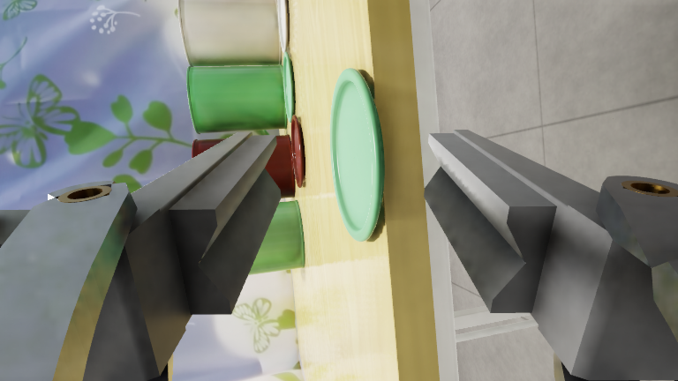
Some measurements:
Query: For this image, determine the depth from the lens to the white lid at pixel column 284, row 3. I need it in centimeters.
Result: roughly 39.8cm
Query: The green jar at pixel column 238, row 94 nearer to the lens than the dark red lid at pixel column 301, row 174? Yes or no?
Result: no
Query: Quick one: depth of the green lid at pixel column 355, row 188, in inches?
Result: roughly 7.3in
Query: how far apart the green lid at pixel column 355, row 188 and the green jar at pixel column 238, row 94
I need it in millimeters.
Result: roughly 387mm
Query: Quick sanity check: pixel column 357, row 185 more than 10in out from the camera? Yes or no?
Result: no
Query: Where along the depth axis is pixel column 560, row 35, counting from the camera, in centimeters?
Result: roughly 90.4cm
